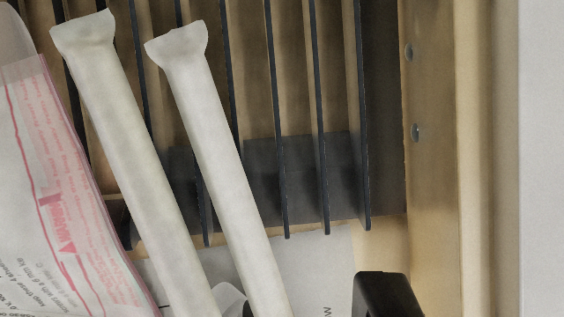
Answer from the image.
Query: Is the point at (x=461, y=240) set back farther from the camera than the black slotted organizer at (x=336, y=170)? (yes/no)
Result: no
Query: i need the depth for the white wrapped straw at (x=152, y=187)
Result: 23.7 centimetres
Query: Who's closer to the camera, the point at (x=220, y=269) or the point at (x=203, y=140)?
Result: the point at (x=203, y=140)
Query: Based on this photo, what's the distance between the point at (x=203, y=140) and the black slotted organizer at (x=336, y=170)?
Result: 6.9 centimetres
